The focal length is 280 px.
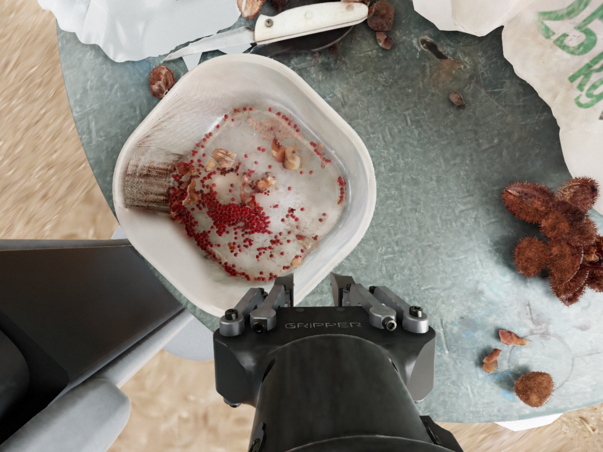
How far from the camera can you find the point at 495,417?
33.8cm

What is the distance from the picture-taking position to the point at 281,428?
0.061 meters

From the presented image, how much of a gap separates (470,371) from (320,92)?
0.368 metres

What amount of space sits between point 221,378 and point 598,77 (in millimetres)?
399

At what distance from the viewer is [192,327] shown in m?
0.867

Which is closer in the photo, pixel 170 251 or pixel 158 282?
pixel 170 251

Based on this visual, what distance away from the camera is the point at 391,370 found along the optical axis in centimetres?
8.3

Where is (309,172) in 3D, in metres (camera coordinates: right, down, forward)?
(0.008, -0.060, 0.315)

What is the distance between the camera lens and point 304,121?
306 mm

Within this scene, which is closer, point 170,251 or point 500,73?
point 170,251

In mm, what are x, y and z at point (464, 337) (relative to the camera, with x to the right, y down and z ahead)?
(191, 130, 332)

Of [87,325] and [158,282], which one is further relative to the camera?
[158,282]

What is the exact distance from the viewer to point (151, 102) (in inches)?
12.73

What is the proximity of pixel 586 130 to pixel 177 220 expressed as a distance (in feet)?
1.415

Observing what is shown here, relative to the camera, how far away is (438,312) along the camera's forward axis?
33.1cm

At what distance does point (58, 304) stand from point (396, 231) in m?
0.362

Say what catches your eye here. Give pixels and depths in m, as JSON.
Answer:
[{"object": "pod chaff", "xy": [194, 196], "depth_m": 0.320}, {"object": "white handled knife", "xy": [281, 26], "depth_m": 0.295}, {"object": "brown pod", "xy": [540, 387], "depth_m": 0.307}, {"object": "empty husk", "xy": [251, 4], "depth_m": 0.308}]

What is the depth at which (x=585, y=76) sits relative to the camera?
26.8 cm
